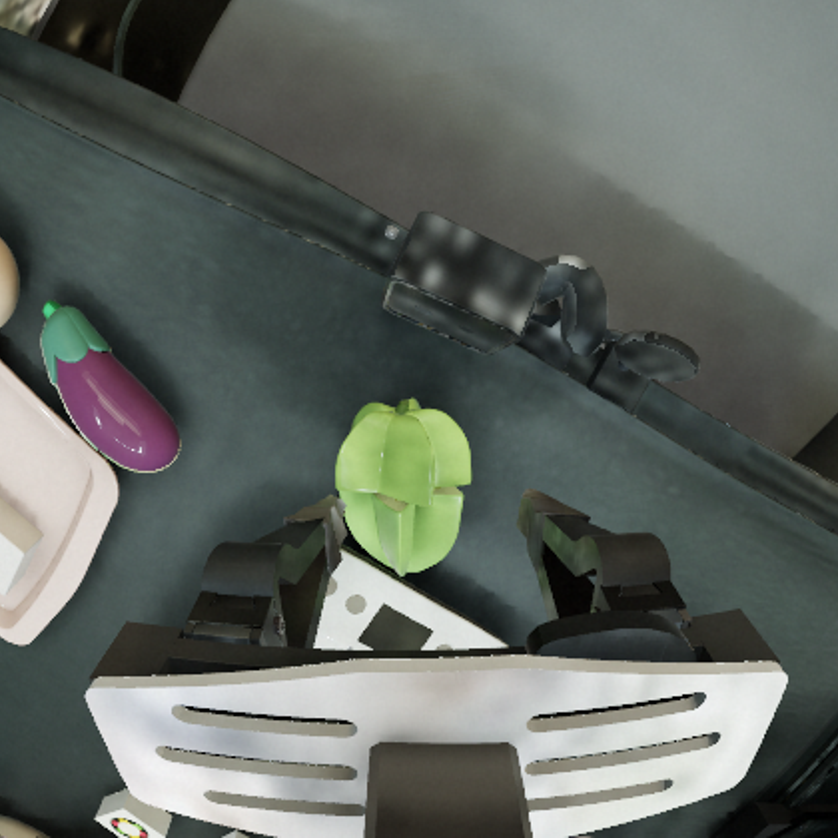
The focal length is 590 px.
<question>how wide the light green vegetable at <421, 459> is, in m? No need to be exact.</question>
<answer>0.05 m, roughly.</answer>
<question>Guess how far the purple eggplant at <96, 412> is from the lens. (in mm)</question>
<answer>I'd estimate 207 mm.</answer>
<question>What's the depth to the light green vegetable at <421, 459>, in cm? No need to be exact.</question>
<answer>About 20 cm from the camera.</answer>
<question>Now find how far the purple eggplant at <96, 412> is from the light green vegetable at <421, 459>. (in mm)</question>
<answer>Straight line: 127 mm.</answer>
